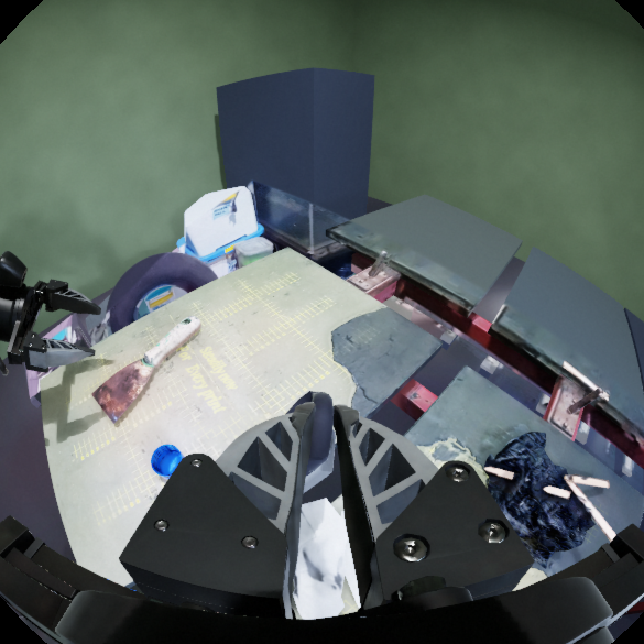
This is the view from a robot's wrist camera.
In the end effector frame, the vertical misalignment between the approach axis and the long wooden stick seen at (571, 484) is 15.1 centimeters down.
Moving straight along its axis, the tool tip reaches the level of the rusty putty knife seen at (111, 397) after 20.7 centimeters.
With respect to the fingers, the rusty putty knife is located on the left.
In the left-right direction, the long wooden stick seen at (571, 484) is displaced from the claw by 26.9 centimeters right.
